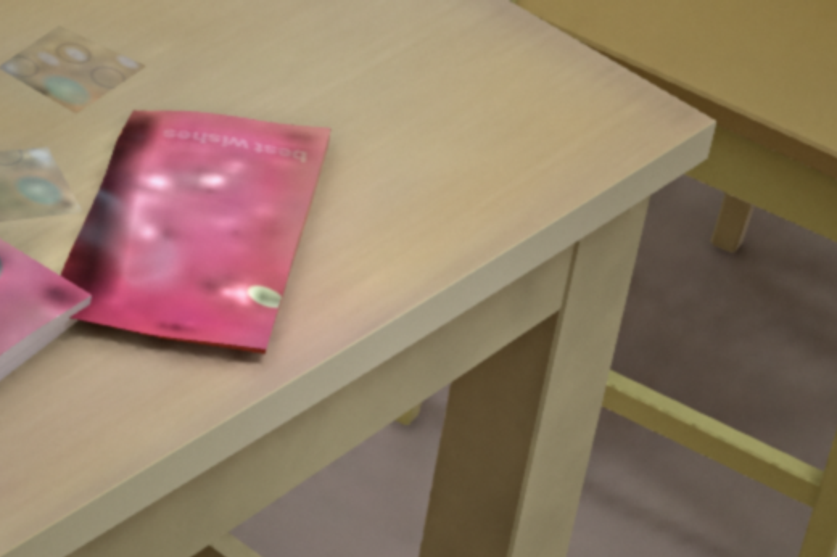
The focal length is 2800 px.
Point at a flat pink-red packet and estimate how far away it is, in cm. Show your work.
Position in the image: (155, 232)
Edge pixels: (94, 199), (299, 245)
Size in the image = sqrt((299 - 94)^2 + (245 - 199)^2) = 210 px
Real size: about 11.7 cm
Distance from the camera = focal length * real size / size in the image = 2800 * 11.7 / 210 = 156.0 cm
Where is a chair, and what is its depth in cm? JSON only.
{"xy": [739, 221], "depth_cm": 282.4}
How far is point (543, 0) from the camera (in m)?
2.284
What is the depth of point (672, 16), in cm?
228.9
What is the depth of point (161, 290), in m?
1.520
